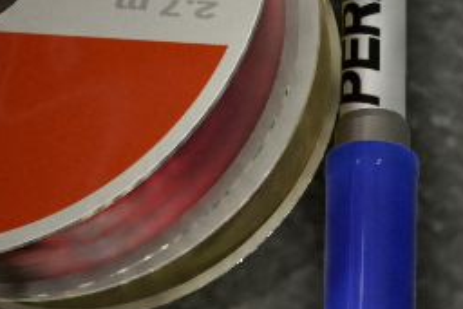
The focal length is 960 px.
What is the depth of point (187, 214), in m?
0.165
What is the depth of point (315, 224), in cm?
18.5
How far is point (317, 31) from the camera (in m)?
0.174
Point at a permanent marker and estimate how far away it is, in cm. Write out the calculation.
Pixel: (375, 71)
Edges: (341, 51), (405, 51)
Span in the image = 405 - 341 = 64 px
Real span: about 1.2 cm
Depth = focal length * real span / span in the image = 960 * 1.2 / 64 = 18.0 cm
